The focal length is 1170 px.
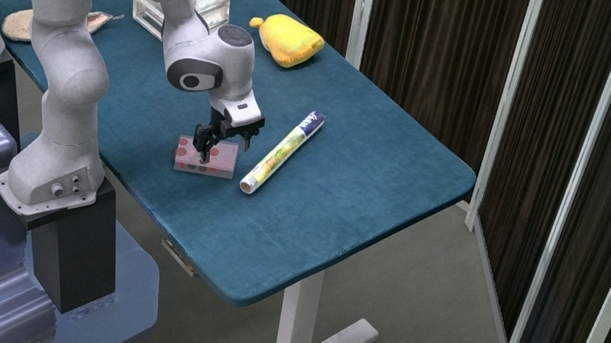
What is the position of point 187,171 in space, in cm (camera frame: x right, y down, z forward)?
(-26.3, 0.1, 259.9)

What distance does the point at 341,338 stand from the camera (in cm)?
321.1

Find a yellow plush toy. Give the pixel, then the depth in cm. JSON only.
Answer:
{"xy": [280, 37], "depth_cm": 287.4}

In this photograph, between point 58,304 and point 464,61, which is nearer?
point 58,304

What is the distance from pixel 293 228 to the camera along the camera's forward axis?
250.9 centimetres

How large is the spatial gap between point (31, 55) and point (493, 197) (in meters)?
1.384

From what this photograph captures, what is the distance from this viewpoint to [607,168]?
8.292ft

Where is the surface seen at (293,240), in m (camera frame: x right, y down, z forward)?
(-0.026, 0.146, 2.485)

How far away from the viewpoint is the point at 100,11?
2.988m

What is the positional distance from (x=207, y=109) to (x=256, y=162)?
0.209 m

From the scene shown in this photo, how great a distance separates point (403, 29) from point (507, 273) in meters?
0.794

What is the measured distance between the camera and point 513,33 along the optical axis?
10.391ft

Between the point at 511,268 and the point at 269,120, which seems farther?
the point at 511,268

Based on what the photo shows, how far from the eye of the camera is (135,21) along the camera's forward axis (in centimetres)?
297.6

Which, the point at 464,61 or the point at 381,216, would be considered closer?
the point at 381,216

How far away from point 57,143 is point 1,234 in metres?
0.408

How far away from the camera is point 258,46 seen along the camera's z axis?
2.959m

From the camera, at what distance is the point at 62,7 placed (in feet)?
7.040
